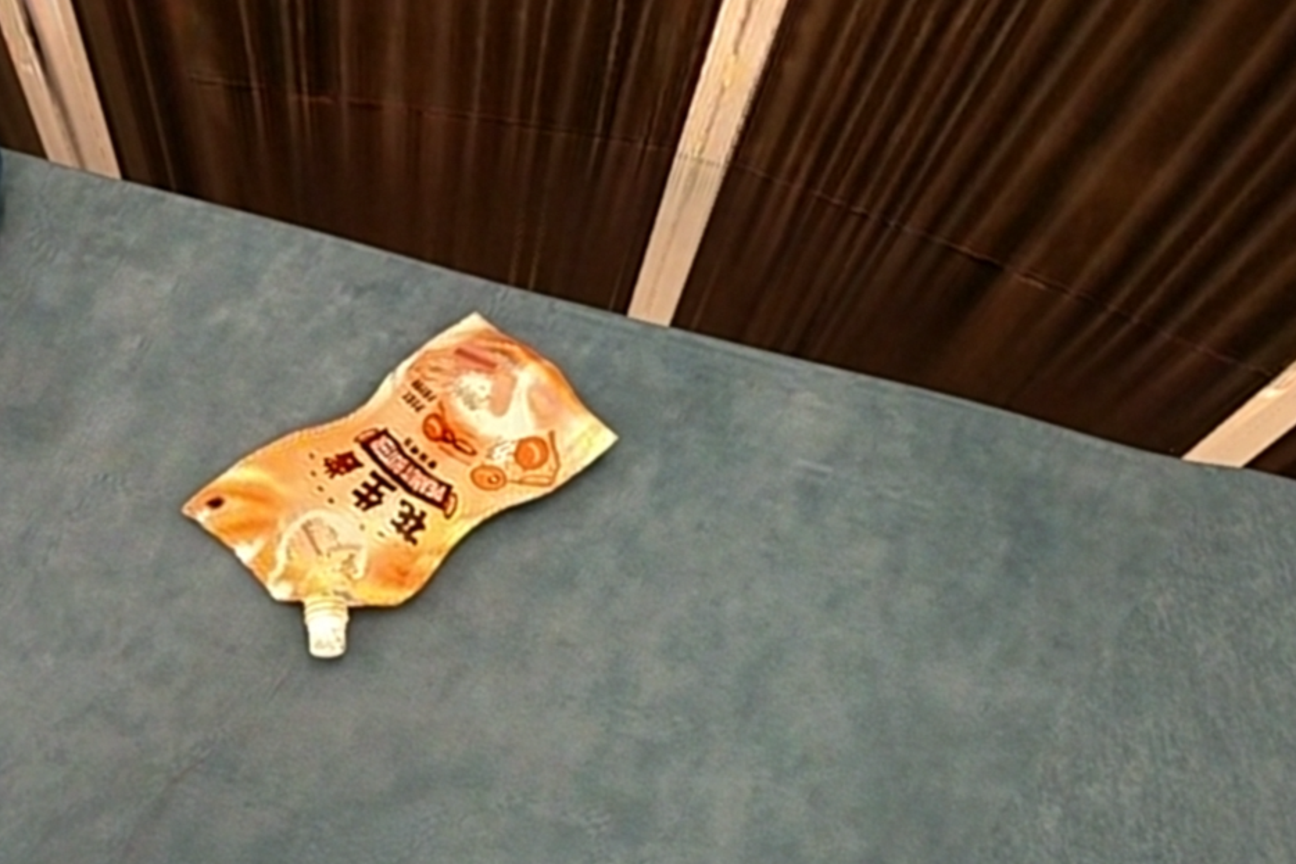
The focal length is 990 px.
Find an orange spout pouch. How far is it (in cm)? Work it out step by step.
Position in the image: (432, 468)
Opposite edges: (258, 578), (549, 362)
Size in pixels = √((549 - 258)² + (578 - 362)²) = 362 px
Real size ≈ 17.9 cm
Depth = focal length · real size / size in pixels = 990 · 17.9 / 362 = 49.0 cm
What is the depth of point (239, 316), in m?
0.537
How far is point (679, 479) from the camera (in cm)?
53.0
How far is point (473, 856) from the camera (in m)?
0.419
